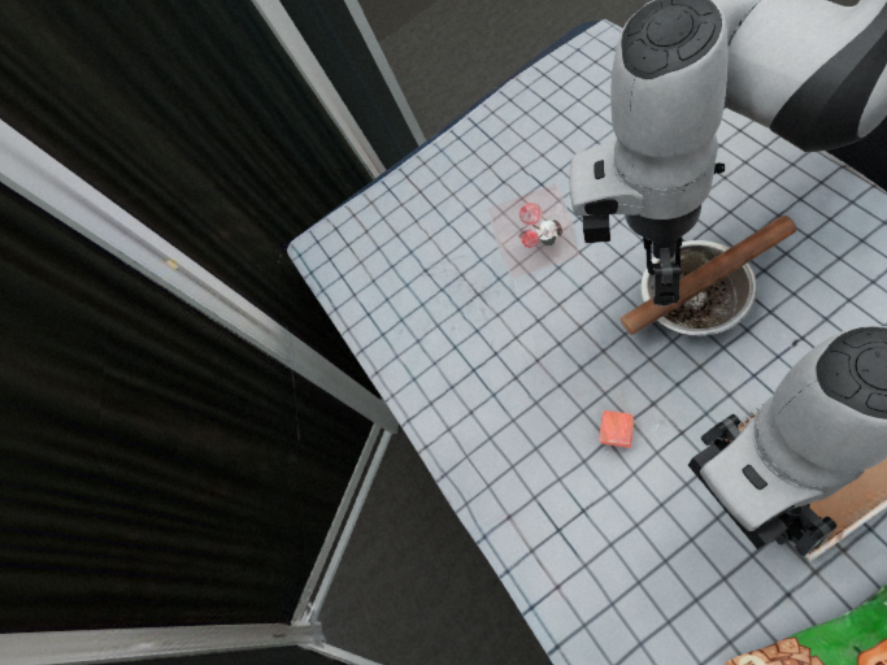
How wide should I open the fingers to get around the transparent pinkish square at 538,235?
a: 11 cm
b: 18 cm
a

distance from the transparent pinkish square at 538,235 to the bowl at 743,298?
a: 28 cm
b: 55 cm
a

